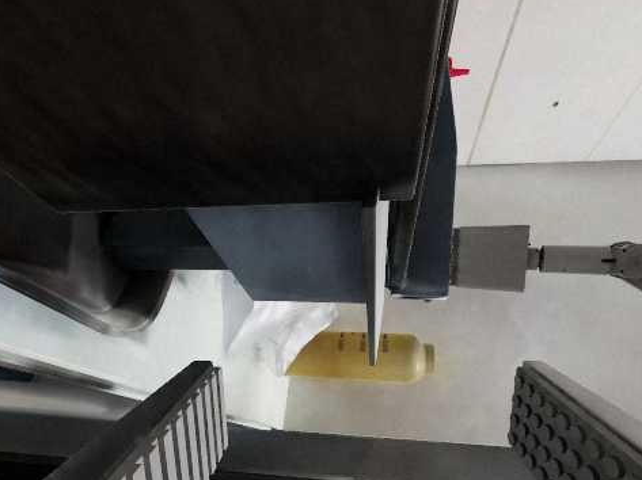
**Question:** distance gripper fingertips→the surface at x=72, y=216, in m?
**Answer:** Around 0.18 metres.

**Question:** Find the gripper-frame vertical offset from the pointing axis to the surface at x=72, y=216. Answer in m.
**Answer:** Up: 0.05 metres.

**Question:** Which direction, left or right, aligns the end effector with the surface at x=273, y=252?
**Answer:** Left.

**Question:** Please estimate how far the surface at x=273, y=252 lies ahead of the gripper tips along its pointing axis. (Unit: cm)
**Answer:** Around 6 centimetres.

